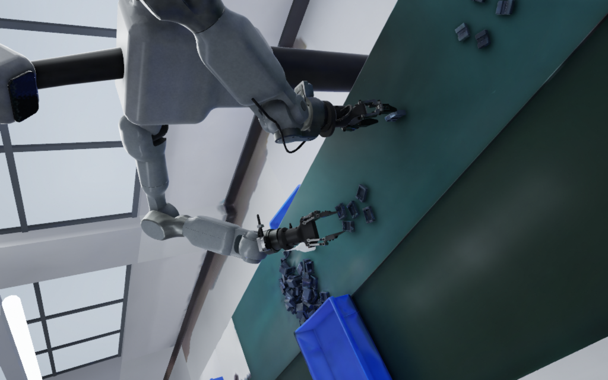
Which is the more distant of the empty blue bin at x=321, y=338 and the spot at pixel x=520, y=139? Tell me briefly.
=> I think the empty blue bin at x=321, y=338.
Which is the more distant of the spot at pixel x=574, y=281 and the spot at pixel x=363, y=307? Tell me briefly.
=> I think the spot at pixel x=363, y=307.
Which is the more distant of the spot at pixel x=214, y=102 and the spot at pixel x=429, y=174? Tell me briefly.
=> I think the spot at pixel x=214, y=102.
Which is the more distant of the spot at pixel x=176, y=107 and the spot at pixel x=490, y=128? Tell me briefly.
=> I think the spot at pixel x=176, y=107.
